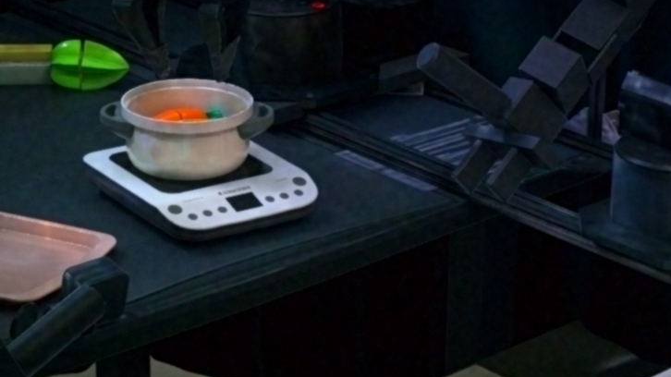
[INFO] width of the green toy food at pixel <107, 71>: 0.05 m.
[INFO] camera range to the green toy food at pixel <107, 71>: 2.23 m.
